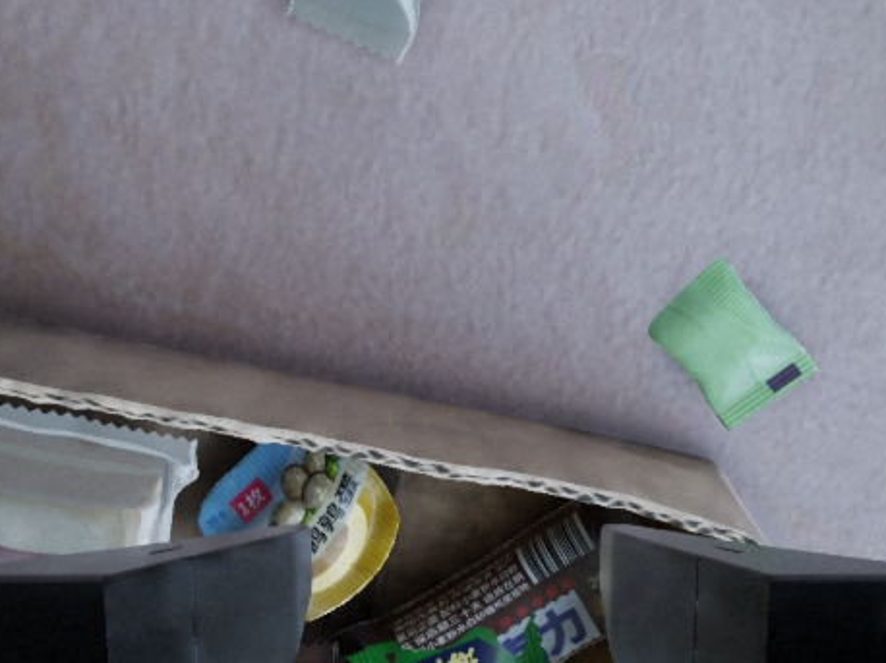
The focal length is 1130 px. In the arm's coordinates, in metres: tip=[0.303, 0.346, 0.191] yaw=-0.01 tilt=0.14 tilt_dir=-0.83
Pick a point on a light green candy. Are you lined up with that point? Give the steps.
Light green candy: at (712, 335)
Spot straight below the gripper: (424, 318)
Gap right in the image ≈ 0.070 m
Gap up in the image ≈ -0.004 m
Image right, in the arm's axes = (cos(yaw), sin(yaw)) = (cos(-0.01), sin(-0.01)) = (1.000, -0.010)
Image up, in the arm's axes = (-sin(yaw), cos(yaw)) = (0.010, 1.000)
Move = gap right * image right + gap up * image up = 0.070 * (1.000, -0.010) + (-0.004) * (0.010, 1.000) = (0.070, -0.005) m
New position = tip + move = (0.303, 0.346) + (0.070, -0.005) = (0.373, 0.341) m
Length of the move = sqrt(0.070^2 + (-0.005)^2) = 0.070 m
Lined up (within 0.02 m)? 0.070 >= 0.02, so no
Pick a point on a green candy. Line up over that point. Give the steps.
Green candy: at (383, 12)
Spot straight below the gripper: (424, 318)
Gap right in the image ≈ -0.009 m
Gap up in the image ≈ 0.074 m
Image right, in the arm's axes = (cos(yaw), sin(yaw)) = (cos(-0.01), sin(-0.01)) = (1.000, -0.010)
Image up, in the arm's axes = (-sin(yaw), cos(yaw)) = (0.010, 1.000)
Move = gap right * image right + gap up * image up = -0.009 * (1.000, -0.010) + 0.074 * (0.010, 1.000) = (-0.008, 0.074) m
New position = tip + move = (0.303, 0.346) + (-0.008, 0.074) = (0.295, 0.420) m
Length of the move = sqrt((-0.008)^2 + 0.074^2) = 0.074 m
Lined up before moving (within 0.02 m)? 0.074 >= 0.02, so no
